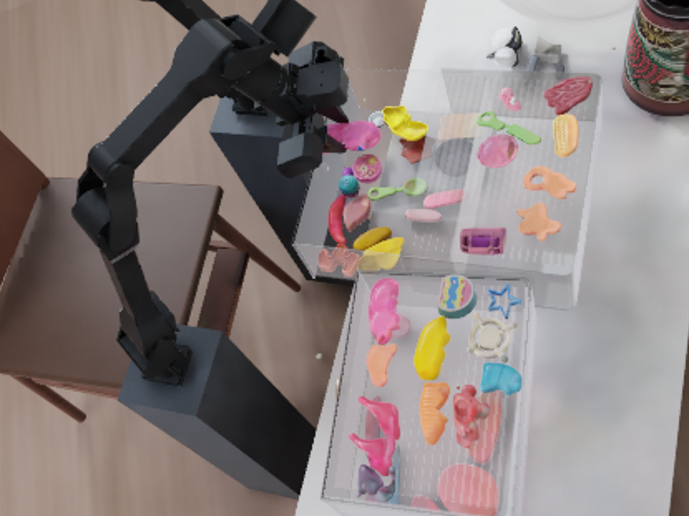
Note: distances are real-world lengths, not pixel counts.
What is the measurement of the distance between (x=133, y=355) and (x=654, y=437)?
734 millimetres

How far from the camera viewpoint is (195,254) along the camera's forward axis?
176.2 centimetres

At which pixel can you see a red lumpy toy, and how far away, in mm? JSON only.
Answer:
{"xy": [470, 428], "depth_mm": 1157}

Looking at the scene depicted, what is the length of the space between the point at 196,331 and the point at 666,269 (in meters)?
0.707

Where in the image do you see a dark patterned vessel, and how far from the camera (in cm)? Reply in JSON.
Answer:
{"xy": [656, 52], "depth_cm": 133.5}

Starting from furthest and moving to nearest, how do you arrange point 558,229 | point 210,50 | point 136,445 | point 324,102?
point 136,445, point 558,229, point 324,102, point 210,50

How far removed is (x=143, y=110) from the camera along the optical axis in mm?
1080

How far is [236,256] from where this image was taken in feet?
6.421

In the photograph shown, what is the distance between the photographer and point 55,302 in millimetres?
1789

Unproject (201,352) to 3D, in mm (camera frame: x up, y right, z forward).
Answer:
(-148, -225, 1455)

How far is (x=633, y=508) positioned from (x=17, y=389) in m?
1.575

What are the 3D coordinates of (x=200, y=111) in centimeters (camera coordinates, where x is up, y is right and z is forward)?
(39.6, -39.2, 250.5)

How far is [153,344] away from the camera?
1327mm

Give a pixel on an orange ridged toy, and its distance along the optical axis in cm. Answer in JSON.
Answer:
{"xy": [429, 407], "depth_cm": 118.4}

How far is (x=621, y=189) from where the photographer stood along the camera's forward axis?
4.617 feet

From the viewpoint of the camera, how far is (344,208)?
148.3cm

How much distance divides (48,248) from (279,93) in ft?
2.897

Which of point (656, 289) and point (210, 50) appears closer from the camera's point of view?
point (210, 50)

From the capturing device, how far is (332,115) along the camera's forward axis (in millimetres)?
1271

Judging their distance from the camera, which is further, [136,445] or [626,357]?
[136,445]
